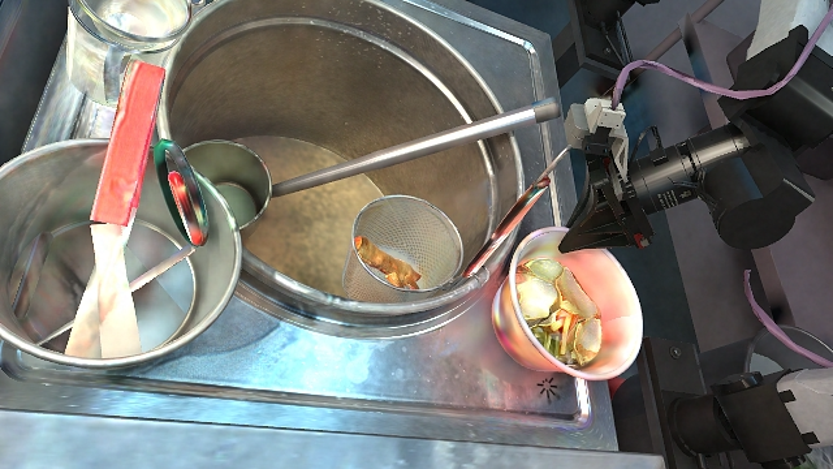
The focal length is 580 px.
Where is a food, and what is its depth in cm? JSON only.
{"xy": [586, 345], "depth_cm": 62.0}
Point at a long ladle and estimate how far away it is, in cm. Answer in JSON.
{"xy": [246, 176], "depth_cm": 83.3}
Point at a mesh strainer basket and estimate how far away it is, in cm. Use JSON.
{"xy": [387, 220], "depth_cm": 73.9}
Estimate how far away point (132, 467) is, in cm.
35.1
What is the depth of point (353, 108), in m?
0.888
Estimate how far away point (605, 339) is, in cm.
63.7
